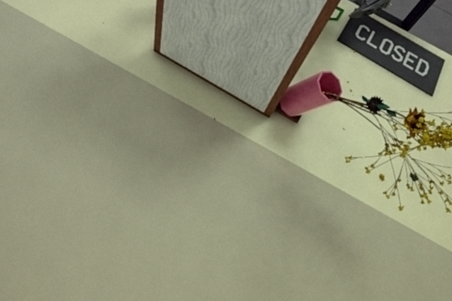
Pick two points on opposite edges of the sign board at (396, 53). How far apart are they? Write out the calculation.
Physical size ≈ 20.4 cm
Edge pixels: (345, 24), (438, 78)
Apparent size = √((438 - 345)² + (78 - 24)²) = 108 px
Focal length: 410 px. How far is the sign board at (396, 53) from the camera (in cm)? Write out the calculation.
Depth = focal length · physical size / apparent size = 410 · 20.4 / 108 = 77.4 cm
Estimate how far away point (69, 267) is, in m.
0.486
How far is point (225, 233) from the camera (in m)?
0.547
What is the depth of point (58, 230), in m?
0.503
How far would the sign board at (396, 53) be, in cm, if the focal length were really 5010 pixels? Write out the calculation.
Depth = focal length · physical size / apparent size = 5010 · 20.4 / 108 = 946.3 cm
